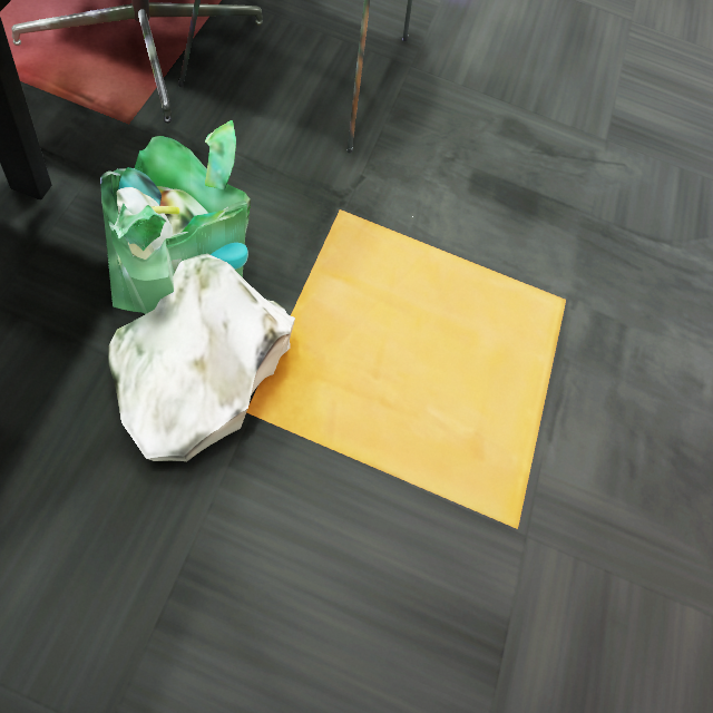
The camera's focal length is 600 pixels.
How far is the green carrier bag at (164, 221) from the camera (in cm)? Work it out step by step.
True span ≈ 29.2 cm
Endpoints: (105, 234), (250, 204)
Span in the image = √((250 − 105)² + (234 − 204)²) = 148 px
Distance = focal length × true span / span in the image = 600 × 29.2 / 148 = 118.4 cm
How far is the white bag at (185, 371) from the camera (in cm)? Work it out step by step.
True span ≈ 36.5 cm
Endpoints: (129, 432), (258, 294)
Span in the image = √((258 − 129)² + (432 − 294)²) = 189 px
Distance = focal length × true span / span in the image = 600 × 36.5 / 189 = 115.9 cm
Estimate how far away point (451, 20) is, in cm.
191.7
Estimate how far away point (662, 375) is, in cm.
142.6
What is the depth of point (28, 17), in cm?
170.5
